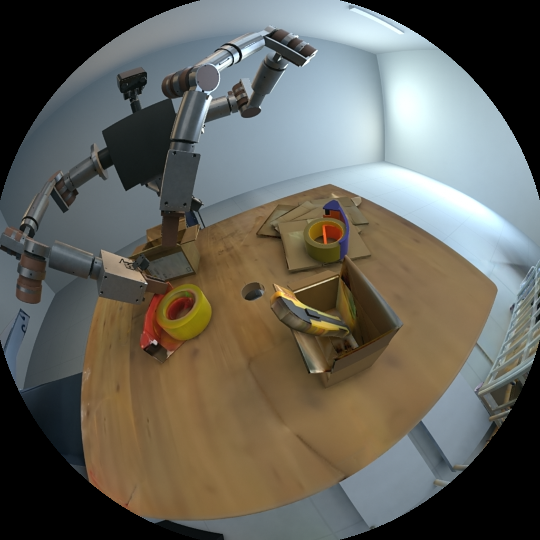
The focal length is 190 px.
Measured point to point, the yellow tape roll at (203, 307) and point (367, 248) are 15.4 in apart.
Looking through the camera, the flat carton at (295, 258) is about 17.0 in away.
Of the small brown box at (376, 325) and the yellow tape roll at (203, 307), the one farther from the camera is the yellow tape roll.
